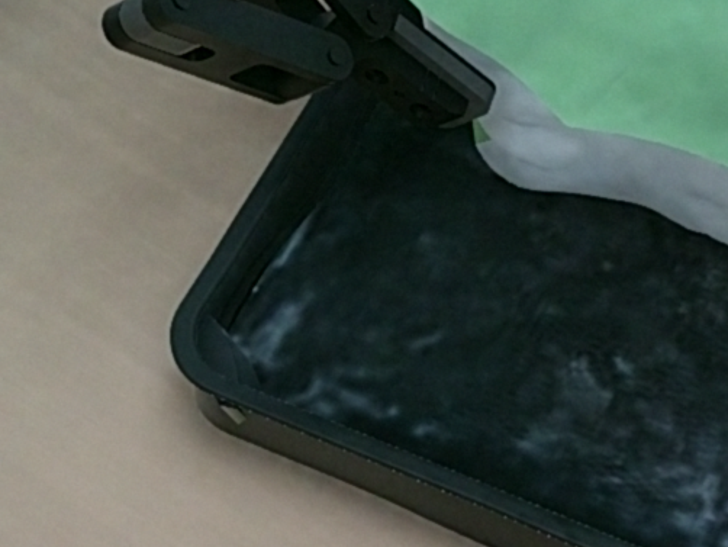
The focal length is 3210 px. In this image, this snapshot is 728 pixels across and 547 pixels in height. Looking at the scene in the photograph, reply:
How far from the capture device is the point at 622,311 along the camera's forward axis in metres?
0.875

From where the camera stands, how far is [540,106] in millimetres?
850

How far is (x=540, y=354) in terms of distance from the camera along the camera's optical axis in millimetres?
867

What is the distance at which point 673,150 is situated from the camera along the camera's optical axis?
854 millimetres

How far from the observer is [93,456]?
2.823ft

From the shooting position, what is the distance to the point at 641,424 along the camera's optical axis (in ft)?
2.802

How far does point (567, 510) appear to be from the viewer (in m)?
0.839

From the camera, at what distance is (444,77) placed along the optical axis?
2.716 ft

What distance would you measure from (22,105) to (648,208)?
0.182 meters

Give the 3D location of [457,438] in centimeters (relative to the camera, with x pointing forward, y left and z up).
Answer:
(85.2, -2.5, -4.4)

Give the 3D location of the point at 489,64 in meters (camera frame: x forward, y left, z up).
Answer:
(0.842, -0.033, 0.055)

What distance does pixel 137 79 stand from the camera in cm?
92.9

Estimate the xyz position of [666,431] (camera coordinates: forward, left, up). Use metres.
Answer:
(0.853, -0.080, -0.042)
